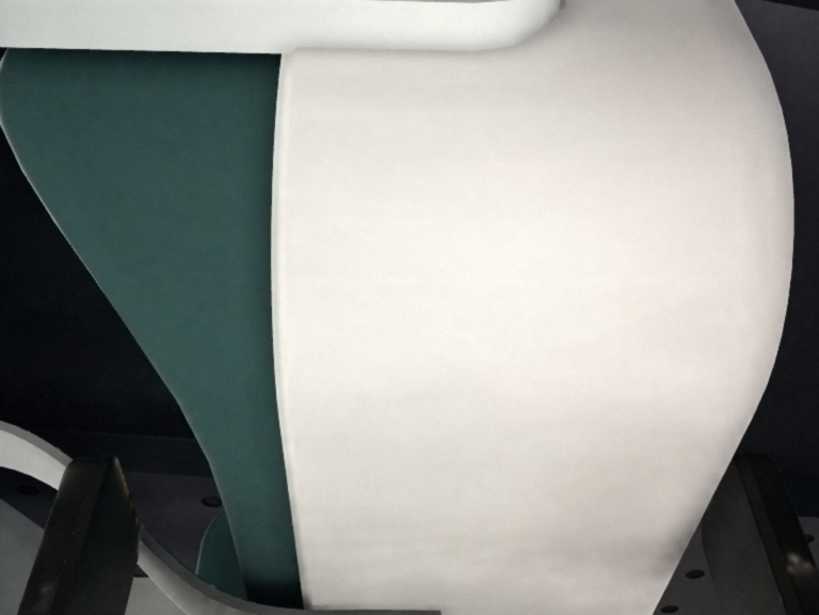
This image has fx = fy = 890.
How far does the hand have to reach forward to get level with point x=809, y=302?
Estimated 6.6 cm.
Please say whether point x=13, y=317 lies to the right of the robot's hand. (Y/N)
N
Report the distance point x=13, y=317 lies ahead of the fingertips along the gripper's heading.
6.5 cm in the pointing direction.
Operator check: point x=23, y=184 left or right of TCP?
Easy: left.
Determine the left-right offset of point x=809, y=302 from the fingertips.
My estimate is 9.3 cm right.
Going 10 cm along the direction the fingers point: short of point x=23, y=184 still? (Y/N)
N
